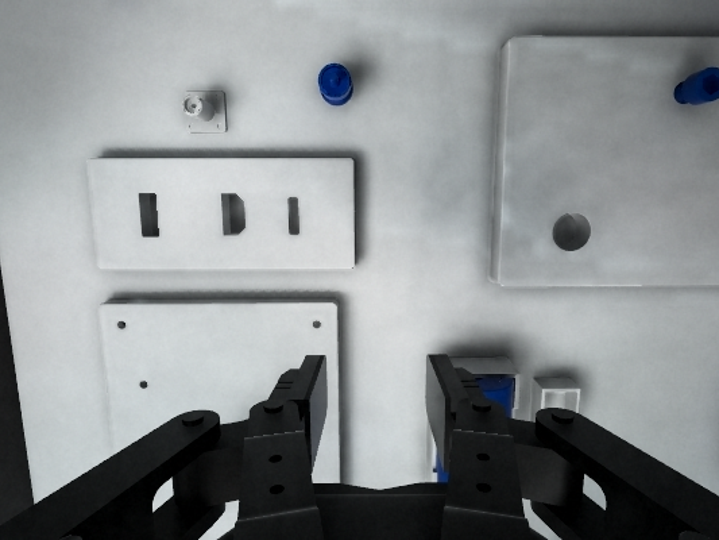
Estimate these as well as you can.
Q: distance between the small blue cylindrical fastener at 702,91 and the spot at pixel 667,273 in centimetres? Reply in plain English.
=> The distance separating the small blue cylindrical fastener at 702,91 and the spot at pixel 667,273 is roughly 7.6 cm.
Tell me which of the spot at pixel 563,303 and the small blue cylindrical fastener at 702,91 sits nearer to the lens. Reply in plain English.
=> Of the spot at pixel 563,303 and the small blue cylindrical fastener at 702,91, nearest the camera position is the small blue cylindrical fastener at 702,91.
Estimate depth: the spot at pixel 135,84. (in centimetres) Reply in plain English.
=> The range from the camera to the spot at pixel 135,84 is 20.1 cm.
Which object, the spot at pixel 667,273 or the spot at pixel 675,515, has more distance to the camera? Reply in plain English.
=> Between the spot at pixel 667,273 and the spot at pixel 675,515, the more distant from the lens is the spot at pixel 667,273.
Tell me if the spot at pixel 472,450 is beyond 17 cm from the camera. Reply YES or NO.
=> NO
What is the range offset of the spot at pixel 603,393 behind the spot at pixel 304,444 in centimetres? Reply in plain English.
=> The spot at pixel 603,393 sits deeper in the scene than the spot at pixel 304,444, by 13.3 cm.
